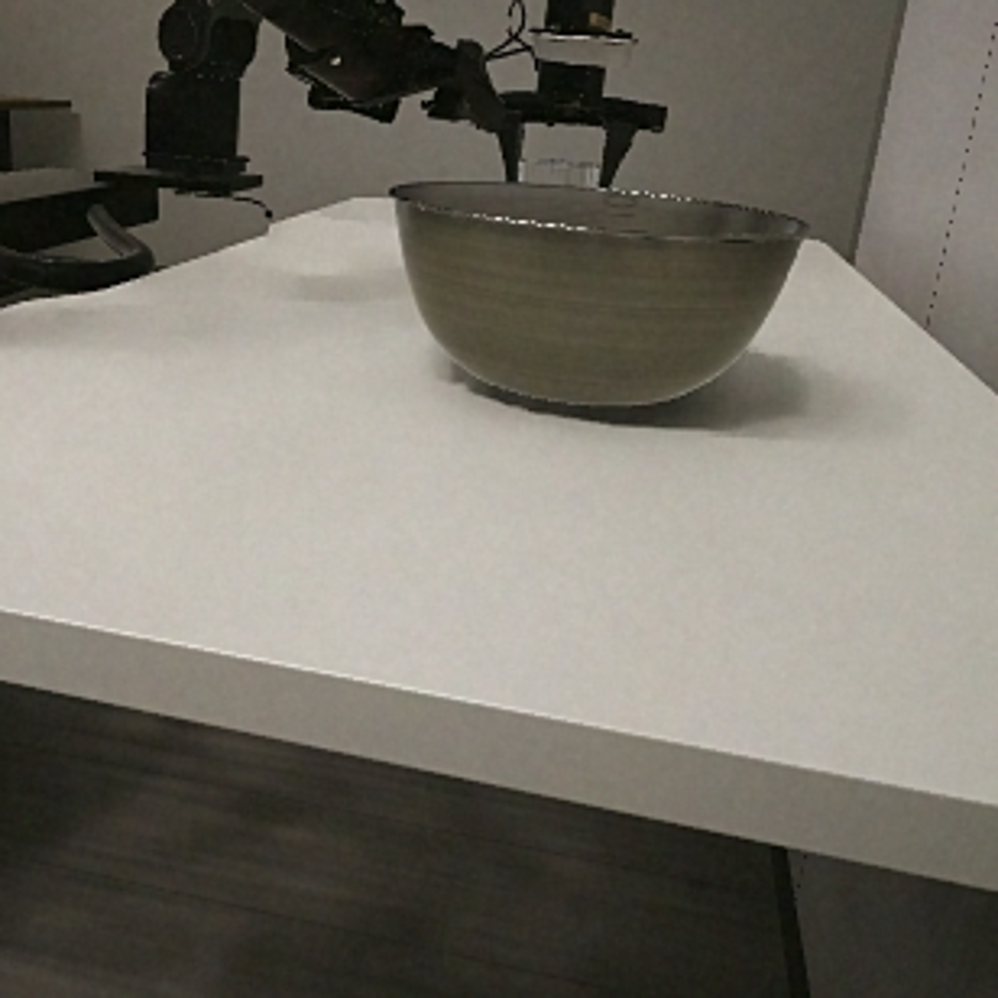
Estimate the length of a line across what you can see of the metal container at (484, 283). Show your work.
Physical size ≈ 17.7 cm
Edge pixels: (408, 281), (770, 311)
Size in pixels = √((770 − 408)² + (311 − 281)²) = 363 px
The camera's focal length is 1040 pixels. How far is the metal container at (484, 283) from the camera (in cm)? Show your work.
Depth = focal length × physical size ÷ size in pixels = 1040 × 17.7 ÷ 363 = 50.7 cm
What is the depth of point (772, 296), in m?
0.505
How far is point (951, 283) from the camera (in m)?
0.887
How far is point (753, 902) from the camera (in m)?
1.224
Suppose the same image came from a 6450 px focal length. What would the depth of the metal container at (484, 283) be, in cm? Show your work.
Depth = focal length × physical size ÷ size in pixels = 6450 × 17.7 ÷ 363 = 314.5 cm
